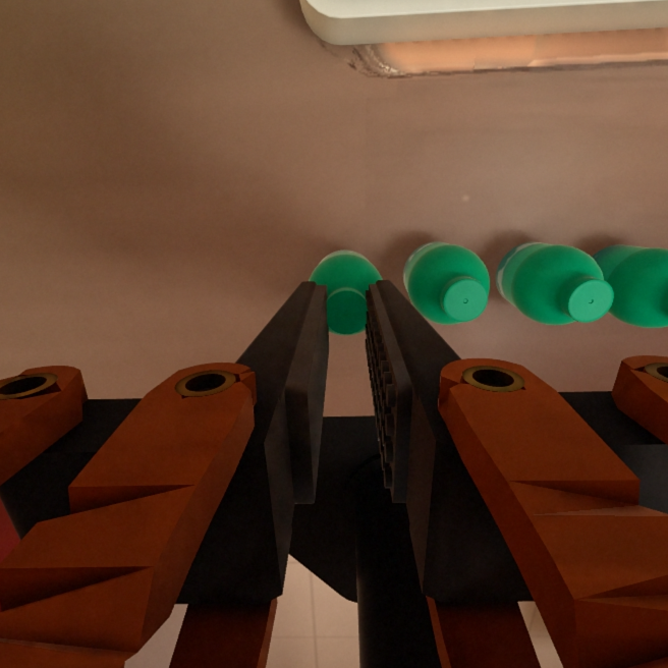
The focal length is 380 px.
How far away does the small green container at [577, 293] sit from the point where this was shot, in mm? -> 104 mm
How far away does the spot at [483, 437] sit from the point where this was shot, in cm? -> 3 cm
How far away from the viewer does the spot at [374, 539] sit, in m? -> 0.46 m
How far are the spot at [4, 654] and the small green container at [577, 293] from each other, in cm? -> 12 cm
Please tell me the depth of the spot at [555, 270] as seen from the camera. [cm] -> 11 cm
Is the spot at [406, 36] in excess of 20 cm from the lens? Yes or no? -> No
